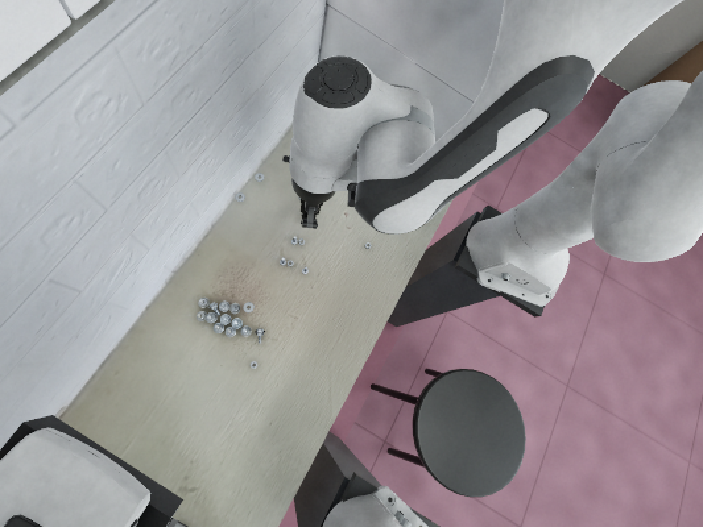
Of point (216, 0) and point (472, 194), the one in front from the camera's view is point (216, 0).
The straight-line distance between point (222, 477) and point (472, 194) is 157.9 cm.
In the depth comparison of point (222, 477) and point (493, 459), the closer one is point (222, 477).
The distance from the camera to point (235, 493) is 58.0 cm.
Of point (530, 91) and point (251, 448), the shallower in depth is point (530, 91).
